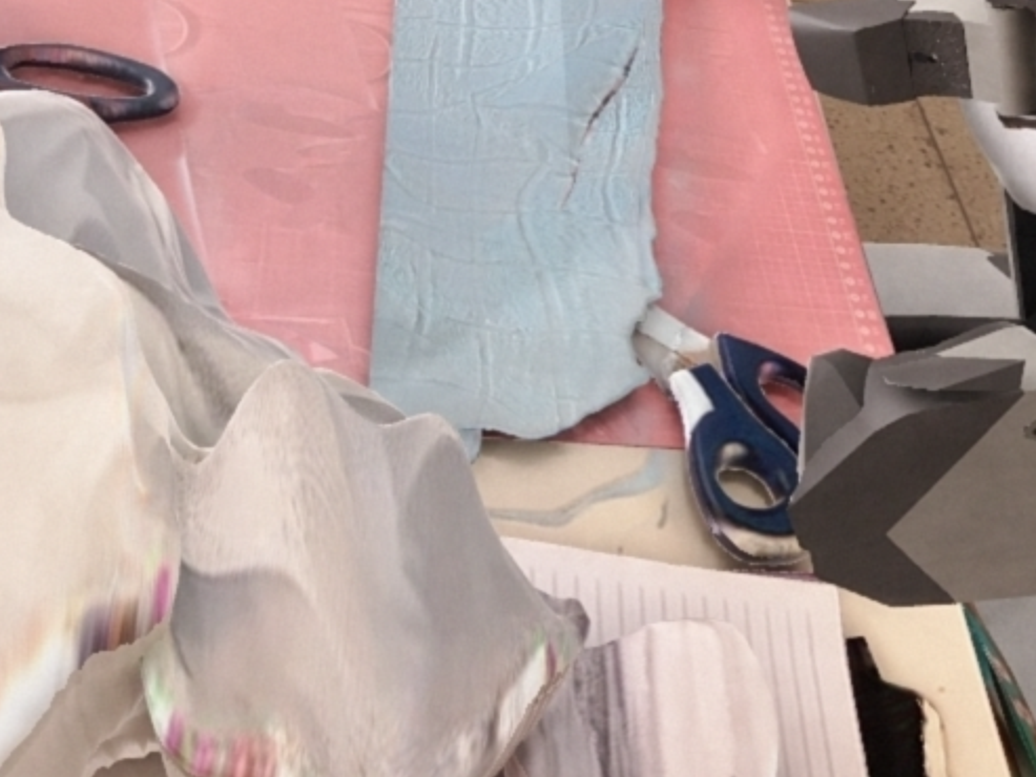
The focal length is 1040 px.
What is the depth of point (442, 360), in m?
0.414
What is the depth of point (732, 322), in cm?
46.6
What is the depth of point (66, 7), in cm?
49.8
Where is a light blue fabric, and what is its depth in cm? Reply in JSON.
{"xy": [469, 284], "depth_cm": 43.7}
